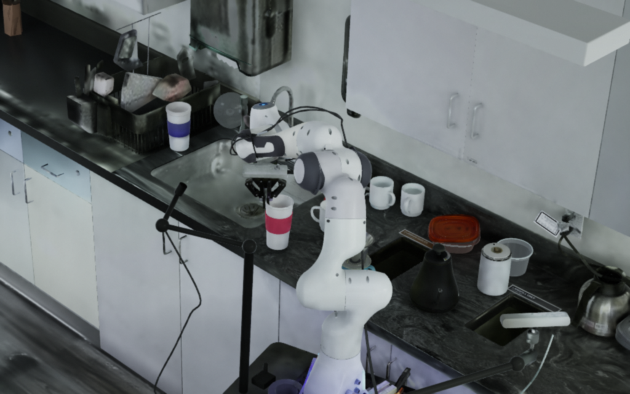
hey which is further back, the spot at [229, 383] or the black gooseneck kettle seen at [444, 298]
Answer in a sentence. In this photo, of the spot at [229, 383] and the black gooseneck kettle seen at [444, 298], the more distant one is the spot at [229, 383].
Need the camera-distance difference: the black dish rack seen at [133, 128] minus the spot at [341, 313]. Use metres. Answer in a sentence. The depth of the black dish rack seen at [133, 128] exceeds that of the spot at [341, 313] by 1.07 meters.
Of the two, the spot at [203, 165] and the white cup seen at [278, 212], which is closest to the camera? Answer in a sentence. Of the spot at [203, 165] and the white cup seen at [278, 212], the shallower in depth is the white cup seen at [278, 212].
I want to know how far the spot at [601, 180] is from the camera. Use metres. Answer in a sentence. The distance between the lens and the spot at [601, 180] is 3.51 meters.
is the camera less than 8 meters away from the spot at [442, 76]
Answer yes or no. Yes
